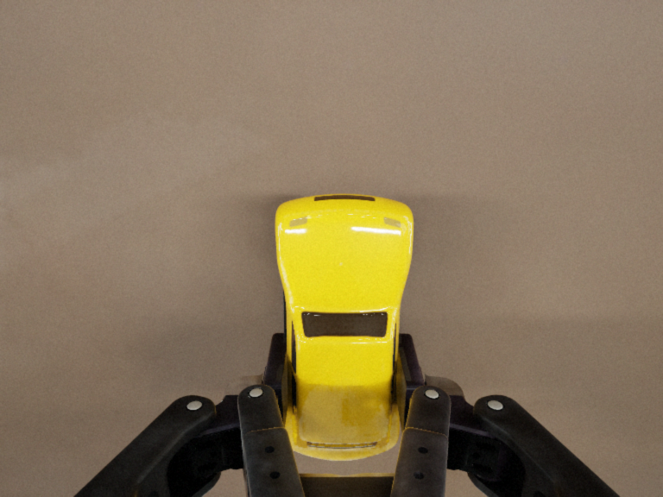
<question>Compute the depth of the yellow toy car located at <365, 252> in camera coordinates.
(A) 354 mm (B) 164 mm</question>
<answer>B</answer>
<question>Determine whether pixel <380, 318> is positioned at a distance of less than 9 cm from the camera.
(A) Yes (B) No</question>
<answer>B</answer>
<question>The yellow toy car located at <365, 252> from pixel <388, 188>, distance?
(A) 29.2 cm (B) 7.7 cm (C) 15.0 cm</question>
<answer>B</answer>
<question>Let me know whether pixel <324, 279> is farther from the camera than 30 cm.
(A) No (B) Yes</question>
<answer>A</answer>
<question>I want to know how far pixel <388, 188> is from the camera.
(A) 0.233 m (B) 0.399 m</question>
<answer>A</answer>
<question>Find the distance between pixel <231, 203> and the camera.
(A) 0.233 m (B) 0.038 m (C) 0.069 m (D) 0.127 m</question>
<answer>A</answer>
